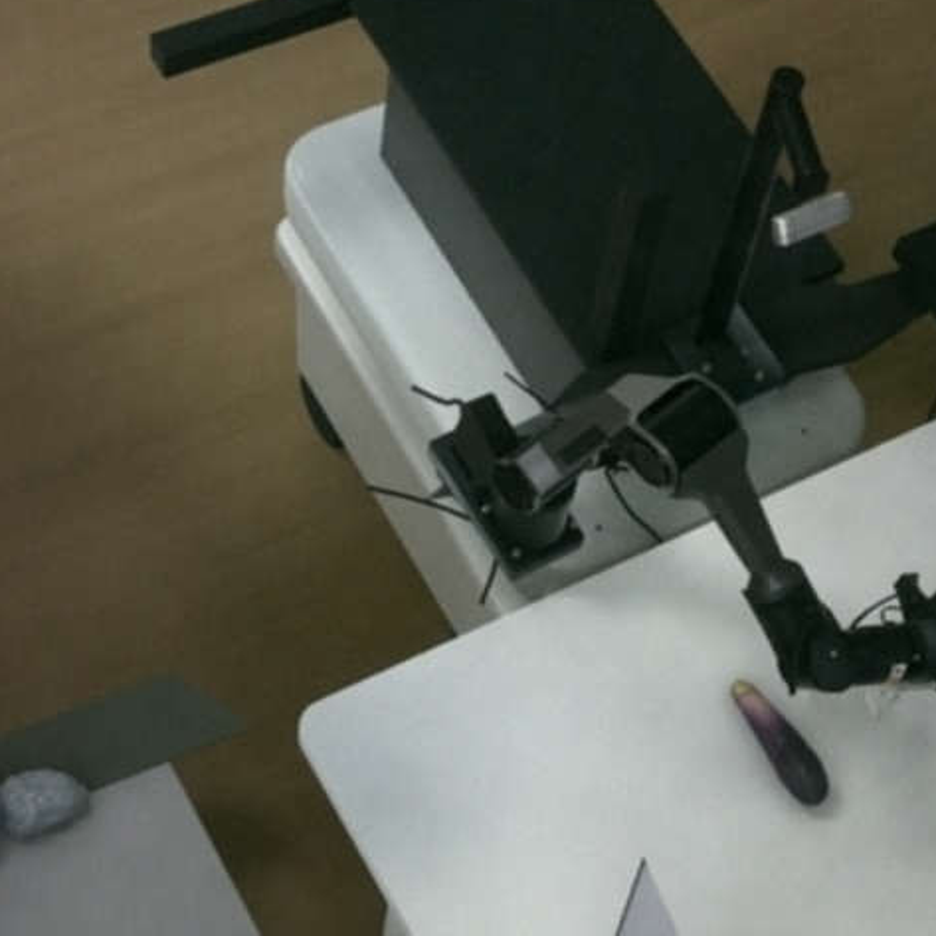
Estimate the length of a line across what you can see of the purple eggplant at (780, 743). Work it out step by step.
True size ≈ 16.0 cm
Edges: (733, 680), (823, 801)
Apparent size = √((823 − 733)² + (801 − 680)²) = 151 px
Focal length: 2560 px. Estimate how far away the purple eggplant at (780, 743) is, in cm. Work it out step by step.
Depth = focal length × true size / apparent size = 2560 × 16.0 / 151 = 271.3 cm
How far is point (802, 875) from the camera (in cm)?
258.3
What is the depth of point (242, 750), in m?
3.357
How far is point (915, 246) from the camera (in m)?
2.960
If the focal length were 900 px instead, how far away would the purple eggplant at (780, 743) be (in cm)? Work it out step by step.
Depth = focal length × true size / apparent size = 900 × 16.0 / 151 = 95.4 cm
